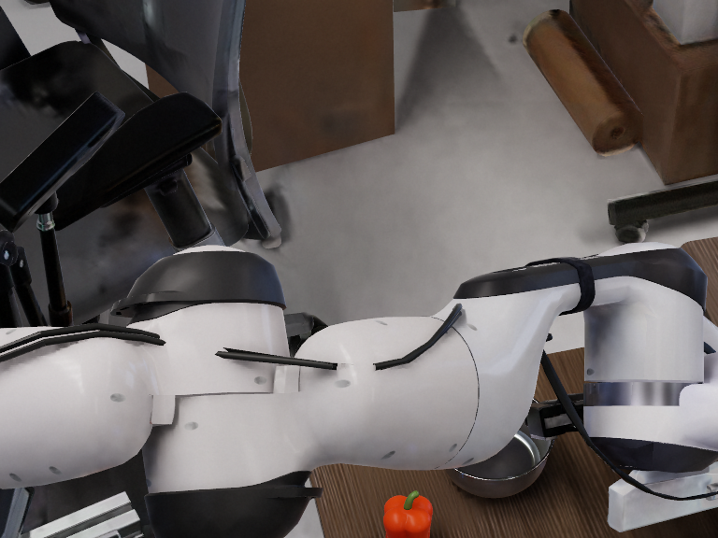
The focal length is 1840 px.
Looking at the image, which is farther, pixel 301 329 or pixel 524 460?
pixel 301 329

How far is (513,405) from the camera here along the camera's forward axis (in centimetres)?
131.0

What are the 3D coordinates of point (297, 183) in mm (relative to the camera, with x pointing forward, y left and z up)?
(3157, 105, 147)

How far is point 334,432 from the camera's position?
48.66 inches

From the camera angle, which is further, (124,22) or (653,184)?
(653,184)

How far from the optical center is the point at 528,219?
307.1 centimetres

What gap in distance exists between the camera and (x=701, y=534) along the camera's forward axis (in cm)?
173.8

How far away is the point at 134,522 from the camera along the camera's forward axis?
1.681 metres

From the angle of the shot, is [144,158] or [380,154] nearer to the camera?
[144,158]

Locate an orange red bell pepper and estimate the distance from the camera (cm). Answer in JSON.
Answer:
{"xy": [417, 513], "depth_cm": 169.7}

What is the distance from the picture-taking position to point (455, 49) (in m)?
3.397

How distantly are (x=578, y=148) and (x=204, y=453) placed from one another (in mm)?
2041

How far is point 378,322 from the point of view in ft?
4.166

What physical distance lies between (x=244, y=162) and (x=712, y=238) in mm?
660

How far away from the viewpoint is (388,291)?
2965 mm

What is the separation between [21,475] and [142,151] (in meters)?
0.874

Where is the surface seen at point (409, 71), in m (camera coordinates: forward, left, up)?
(3.359, -0.091, 0.361)

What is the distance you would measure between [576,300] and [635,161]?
1.800 metres
